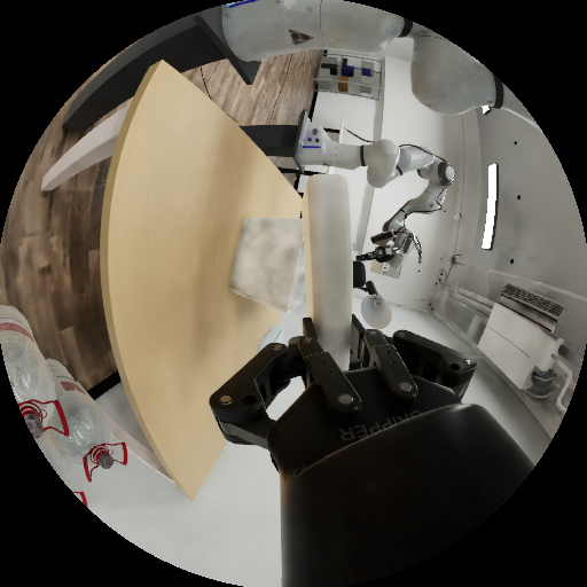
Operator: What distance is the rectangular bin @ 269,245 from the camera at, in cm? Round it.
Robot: Approx. 44 cm
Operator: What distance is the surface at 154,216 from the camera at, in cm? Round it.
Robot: Approx. 20 cm
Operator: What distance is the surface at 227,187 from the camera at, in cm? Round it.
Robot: Approx. 34 cm
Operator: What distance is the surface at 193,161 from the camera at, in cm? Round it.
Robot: Approx. 23 cm
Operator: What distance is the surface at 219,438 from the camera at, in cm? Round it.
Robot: Approx. 57 cm
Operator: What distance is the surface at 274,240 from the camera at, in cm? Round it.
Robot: Approx. 43 cm
